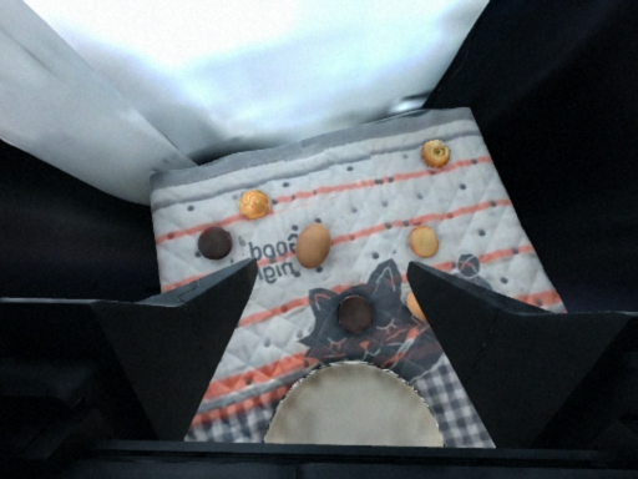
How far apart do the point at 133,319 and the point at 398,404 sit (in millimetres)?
290

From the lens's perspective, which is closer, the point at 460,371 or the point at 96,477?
the point at 96,477

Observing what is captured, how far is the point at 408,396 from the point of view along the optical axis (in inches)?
8.81

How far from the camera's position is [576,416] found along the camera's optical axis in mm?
46

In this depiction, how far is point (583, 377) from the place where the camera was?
42 millimetres

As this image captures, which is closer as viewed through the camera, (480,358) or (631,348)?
(631,348)

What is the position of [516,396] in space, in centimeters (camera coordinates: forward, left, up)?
(5.6, -5.7, -4.5)

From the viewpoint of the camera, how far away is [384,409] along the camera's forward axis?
229mm

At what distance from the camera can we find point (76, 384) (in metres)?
0.04

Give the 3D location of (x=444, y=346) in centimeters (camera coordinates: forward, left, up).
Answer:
(8.2, -5.4, -4.6)

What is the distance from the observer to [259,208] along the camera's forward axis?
0.27m

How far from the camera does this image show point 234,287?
85mm

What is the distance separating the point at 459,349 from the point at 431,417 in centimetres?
21.2

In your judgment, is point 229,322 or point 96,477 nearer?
point 96,477

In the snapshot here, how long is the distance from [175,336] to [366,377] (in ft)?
0.81

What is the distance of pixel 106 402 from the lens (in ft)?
0.14

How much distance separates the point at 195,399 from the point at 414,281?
0.11m
